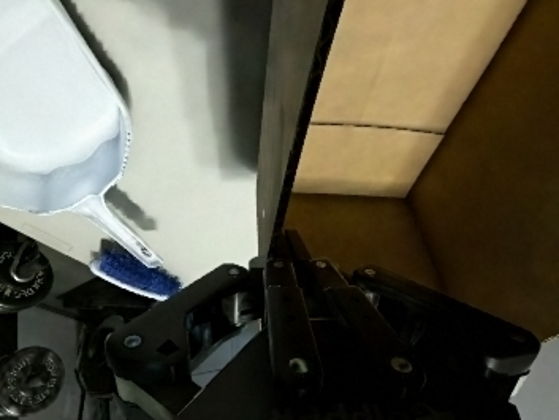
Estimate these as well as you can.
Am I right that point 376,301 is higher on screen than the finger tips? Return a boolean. false
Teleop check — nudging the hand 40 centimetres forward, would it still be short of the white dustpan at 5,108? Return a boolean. false
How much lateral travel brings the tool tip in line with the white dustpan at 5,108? left: 25.8 centimetres
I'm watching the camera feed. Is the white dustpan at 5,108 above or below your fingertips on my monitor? above
